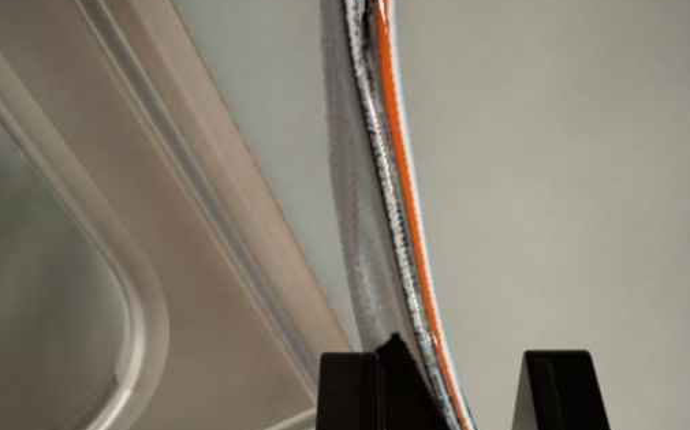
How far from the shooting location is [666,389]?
10.45 inches

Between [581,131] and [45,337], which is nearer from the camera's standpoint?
[581,131]

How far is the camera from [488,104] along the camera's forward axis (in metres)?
0.174

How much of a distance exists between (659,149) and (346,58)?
0.443 feet

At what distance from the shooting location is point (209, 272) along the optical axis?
0.179 meters

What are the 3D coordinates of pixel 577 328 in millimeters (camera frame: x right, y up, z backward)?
(60, -29, -231)

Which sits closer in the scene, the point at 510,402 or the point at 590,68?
the point at 590,68

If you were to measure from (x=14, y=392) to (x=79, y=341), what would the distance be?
0.022 metres

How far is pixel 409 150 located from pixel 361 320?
0.025m

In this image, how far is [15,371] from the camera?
8.76 inches

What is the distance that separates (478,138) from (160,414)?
0.306 feet

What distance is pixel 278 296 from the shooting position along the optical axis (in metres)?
0.186

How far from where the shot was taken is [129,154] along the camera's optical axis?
156 millimetres

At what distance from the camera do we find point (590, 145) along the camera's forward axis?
0.190 m

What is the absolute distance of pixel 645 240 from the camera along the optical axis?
0.711 feet

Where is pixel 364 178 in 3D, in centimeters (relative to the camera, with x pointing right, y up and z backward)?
(0.2, 0.3, -8.5)

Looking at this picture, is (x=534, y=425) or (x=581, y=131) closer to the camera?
(x=534, y=425)
